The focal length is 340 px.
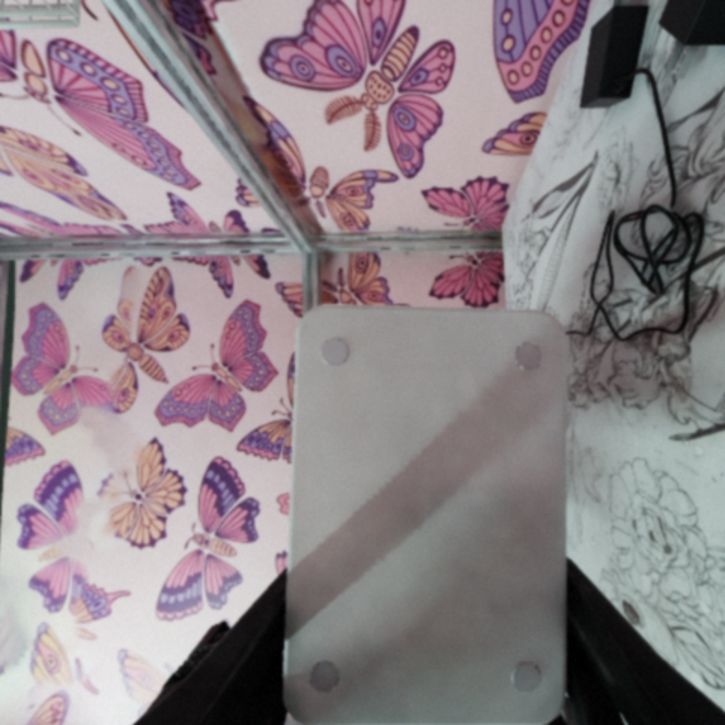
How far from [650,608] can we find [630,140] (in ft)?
1.130

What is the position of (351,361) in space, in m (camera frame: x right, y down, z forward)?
(0.000, 0.001, 0.085)

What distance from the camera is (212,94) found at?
0.443 m

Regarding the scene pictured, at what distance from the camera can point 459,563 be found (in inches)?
2.86

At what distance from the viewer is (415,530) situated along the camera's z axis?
0.076 meters

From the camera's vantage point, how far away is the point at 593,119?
0.279m

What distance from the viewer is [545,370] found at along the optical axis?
74 mm

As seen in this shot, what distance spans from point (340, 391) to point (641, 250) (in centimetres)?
25.6

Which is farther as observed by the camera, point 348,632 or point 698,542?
point 698,542

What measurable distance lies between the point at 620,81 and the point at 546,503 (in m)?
0.304

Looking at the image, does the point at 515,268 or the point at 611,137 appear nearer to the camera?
the point at 611,137

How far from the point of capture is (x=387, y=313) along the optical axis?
84 millimetres

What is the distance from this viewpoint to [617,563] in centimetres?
23.1

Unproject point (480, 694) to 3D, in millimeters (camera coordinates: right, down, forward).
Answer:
(29, 78, 68)

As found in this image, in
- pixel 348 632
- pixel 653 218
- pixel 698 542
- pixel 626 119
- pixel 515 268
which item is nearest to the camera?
pixel 348 632

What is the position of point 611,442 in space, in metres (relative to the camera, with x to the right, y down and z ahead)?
(0.219, 0.071, 0.243)

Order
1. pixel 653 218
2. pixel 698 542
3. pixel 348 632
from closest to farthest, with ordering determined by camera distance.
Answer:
pixel 348 632, pixel 698 542, pixel 653 218

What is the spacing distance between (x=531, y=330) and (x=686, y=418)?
0.184 metres

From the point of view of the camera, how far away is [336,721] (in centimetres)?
7.4

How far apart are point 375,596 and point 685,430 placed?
0.703ft

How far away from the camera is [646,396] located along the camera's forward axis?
200 mm

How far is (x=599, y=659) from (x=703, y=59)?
11.28 inches

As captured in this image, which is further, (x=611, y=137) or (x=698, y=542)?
(x=611, y=137)
